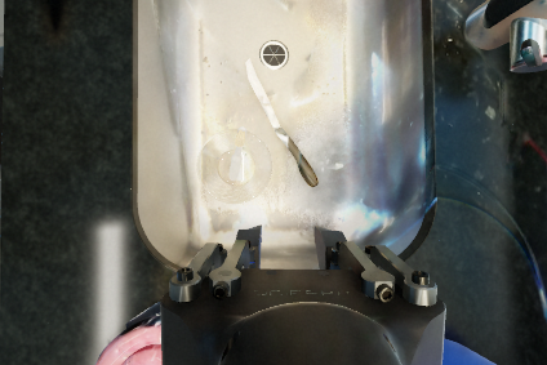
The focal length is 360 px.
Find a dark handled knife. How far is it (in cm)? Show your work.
Location: (303, 164)
Edges: (246, 67), (315, 186)
Size in the image = √((315 − 246)² + (186 − 67)²) = 138 px
True size ≈ 20.5 cm
Distance = focal length × true size ÷ size in the image = 360 × 20.5 ÷ 138 = 53.5 cm
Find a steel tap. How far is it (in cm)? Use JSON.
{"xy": [538, 19], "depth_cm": 32.7}
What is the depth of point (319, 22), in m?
0.546
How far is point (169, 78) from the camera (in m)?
0.499
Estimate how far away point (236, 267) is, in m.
0.128
